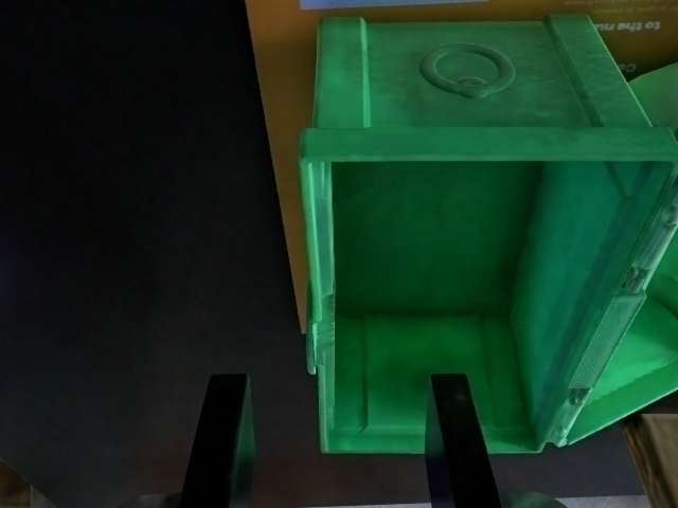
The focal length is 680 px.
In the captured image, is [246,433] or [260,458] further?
[260,458]

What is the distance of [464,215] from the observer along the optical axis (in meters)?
0.227

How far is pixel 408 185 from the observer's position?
21.7 centimetres

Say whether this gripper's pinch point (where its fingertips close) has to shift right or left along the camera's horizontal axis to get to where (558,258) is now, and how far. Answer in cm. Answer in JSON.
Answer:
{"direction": "right", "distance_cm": 6.4}

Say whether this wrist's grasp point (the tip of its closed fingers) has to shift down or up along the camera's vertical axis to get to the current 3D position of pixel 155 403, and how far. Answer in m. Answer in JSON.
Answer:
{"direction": "down", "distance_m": 0.047}

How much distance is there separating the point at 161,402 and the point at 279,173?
7.15 inches

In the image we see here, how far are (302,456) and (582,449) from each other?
6.41 inches

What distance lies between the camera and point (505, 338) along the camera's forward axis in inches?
10.42

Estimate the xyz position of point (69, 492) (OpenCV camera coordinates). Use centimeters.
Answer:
(-17.6, 15.6, 44.4)

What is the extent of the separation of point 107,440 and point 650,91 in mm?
335

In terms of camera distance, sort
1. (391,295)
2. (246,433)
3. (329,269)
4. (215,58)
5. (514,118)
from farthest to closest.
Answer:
(391,295) > (215,58) > (329,269) > (514,118) > (246,433)

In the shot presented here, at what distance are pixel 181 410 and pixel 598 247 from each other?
0.254m

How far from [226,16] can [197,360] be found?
181mm

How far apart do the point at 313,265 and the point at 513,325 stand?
0.128m

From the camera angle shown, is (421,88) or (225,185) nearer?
(421,88)

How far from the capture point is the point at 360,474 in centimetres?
42.3

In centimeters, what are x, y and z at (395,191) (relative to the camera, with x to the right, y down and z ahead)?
(1.8, -2.0, 21.9)

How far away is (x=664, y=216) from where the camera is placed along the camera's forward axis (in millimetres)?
147

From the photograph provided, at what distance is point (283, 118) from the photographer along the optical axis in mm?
204

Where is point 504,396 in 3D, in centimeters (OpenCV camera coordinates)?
(6.1, 5.2, 25.0)

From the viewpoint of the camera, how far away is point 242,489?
0.381 ft

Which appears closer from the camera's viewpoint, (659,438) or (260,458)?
(659,438)

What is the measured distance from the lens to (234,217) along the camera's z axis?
24.6 cm

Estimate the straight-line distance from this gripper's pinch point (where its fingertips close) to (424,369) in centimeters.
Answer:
12.7

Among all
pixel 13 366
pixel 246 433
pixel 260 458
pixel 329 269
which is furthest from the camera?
pixel 260 458

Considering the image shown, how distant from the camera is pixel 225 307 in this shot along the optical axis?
288 mm

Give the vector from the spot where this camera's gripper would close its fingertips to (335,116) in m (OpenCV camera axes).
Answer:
(-0.001, -0.060, 0.014)
